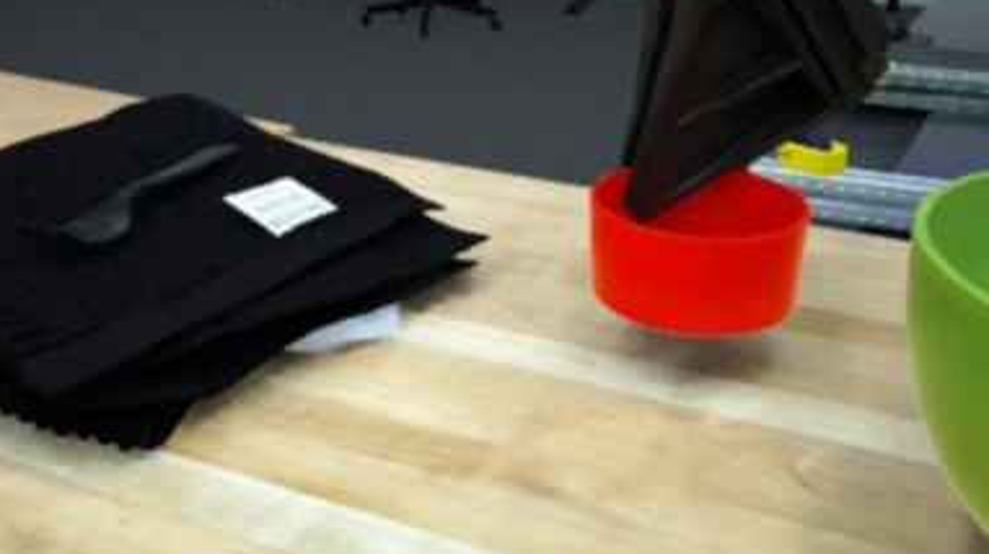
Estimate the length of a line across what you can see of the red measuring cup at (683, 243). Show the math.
True size ~ 7.0 cm
Edge pixels: (590, 243), (805, 243)
Size in pixels = 805 - 590 = 215 px
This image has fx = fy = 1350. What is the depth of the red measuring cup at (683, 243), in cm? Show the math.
Depth = focal length * true size / size in pixels = 1350 * 7.0 / 215 = 44.0 cm
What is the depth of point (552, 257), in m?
0.57
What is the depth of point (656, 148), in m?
0.48
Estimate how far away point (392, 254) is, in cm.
50.8
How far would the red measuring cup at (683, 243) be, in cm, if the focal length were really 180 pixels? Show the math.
Depth = focal length * true size / size in pixels = 180 * 7.0 / 215 = 5.9 cm
